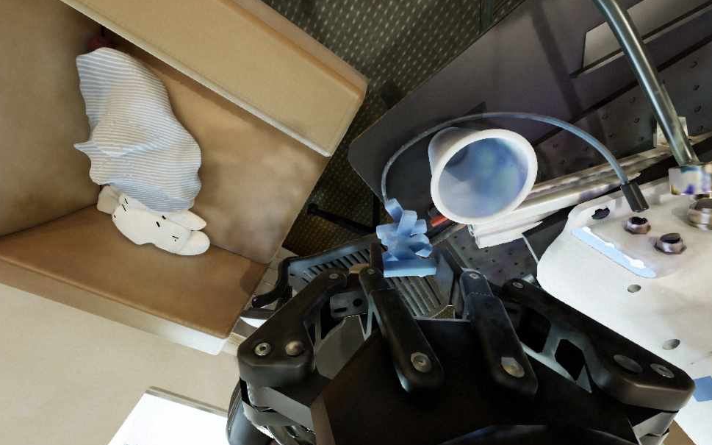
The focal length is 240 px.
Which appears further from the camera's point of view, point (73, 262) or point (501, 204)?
point (73, 262)

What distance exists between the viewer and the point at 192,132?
58.5 cm

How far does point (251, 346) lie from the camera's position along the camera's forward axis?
77 mm

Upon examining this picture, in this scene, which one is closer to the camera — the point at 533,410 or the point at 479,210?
the point at 533,410

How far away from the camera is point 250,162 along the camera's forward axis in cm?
62.0

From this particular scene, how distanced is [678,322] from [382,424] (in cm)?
28.1

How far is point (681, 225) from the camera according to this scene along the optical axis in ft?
0.728

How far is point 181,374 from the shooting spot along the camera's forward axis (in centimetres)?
72.3

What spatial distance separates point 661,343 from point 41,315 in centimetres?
116.8

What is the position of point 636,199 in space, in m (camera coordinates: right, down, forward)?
(0.261, -0.021, 0.222)

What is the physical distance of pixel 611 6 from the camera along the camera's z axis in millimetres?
186

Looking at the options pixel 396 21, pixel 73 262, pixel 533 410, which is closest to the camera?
pixel 533 410

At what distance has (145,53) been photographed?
0.510 m

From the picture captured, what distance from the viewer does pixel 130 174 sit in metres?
0.551

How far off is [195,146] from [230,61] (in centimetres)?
34.1

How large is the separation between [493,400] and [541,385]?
18mm

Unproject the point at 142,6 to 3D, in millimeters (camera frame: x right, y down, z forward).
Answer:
(-251, -254, 286)
